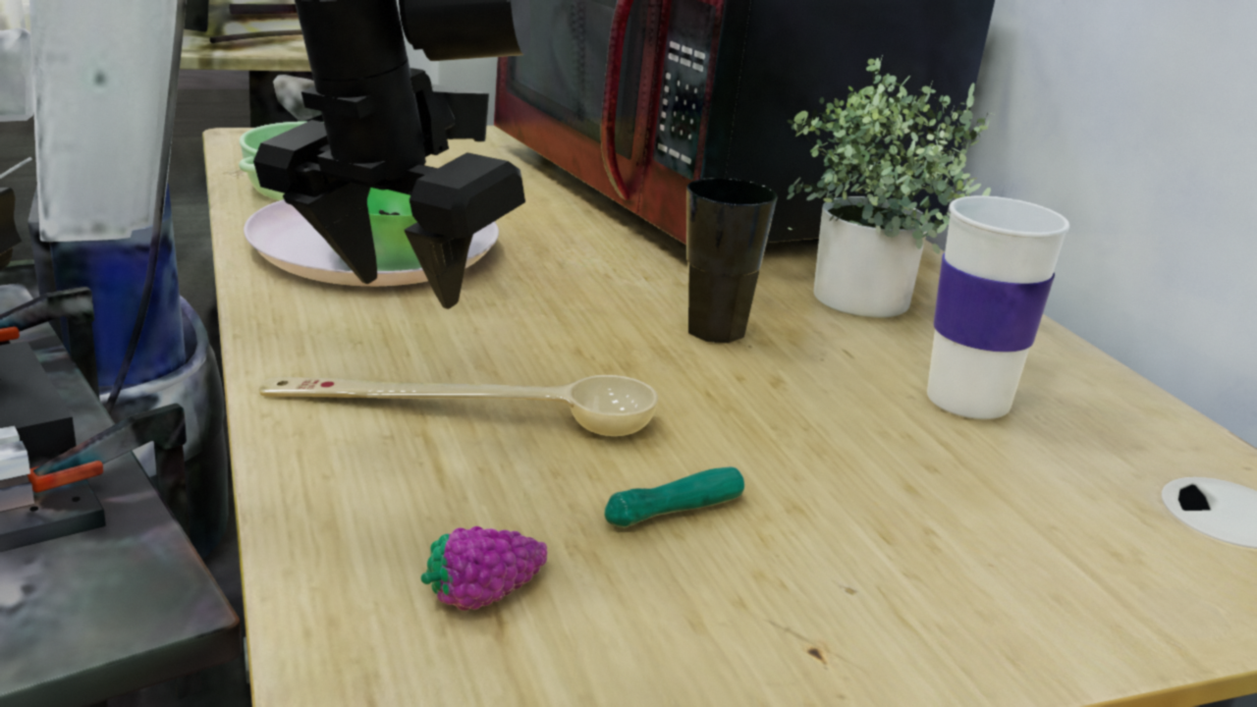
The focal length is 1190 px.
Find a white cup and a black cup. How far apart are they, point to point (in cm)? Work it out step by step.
White cup: pixel (981, 380), depth ≈ 92.4 cm
Black cup: pixel (727, 246), depth ≈ 99.1 cm
Difference across the image ≈ 22.1 cm
Depth difference = 99.1 - 92.4 = 6.7 cm
Distance = √(difference across the image² + depth difference²) = √(22.1² + 6.7²) = 23.1 cm
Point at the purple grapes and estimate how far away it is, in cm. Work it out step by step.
Location: (503, 557)
Edges: (427, 562), (532, 576)
Apparent size = √((532 - 427)² + (576 - 562)²) = 106 px
Actual size ≈ 6.2 cm
Depth = focal length × actual size / apparent size = 1190 × 6.2 / 106 = 69.6 cm
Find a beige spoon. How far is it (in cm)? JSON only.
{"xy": [627, 410], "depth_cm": 89.7}
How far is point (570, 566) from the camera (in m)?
0.722
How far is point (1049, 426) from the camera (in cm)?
94.2
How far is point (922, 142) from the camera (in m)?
1.066
